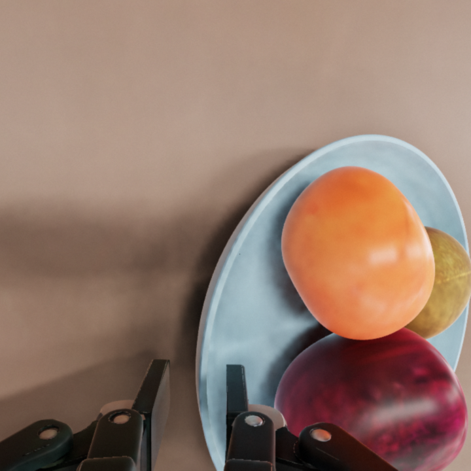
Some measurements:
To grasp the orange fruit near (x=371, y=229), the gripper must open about 55 mm.
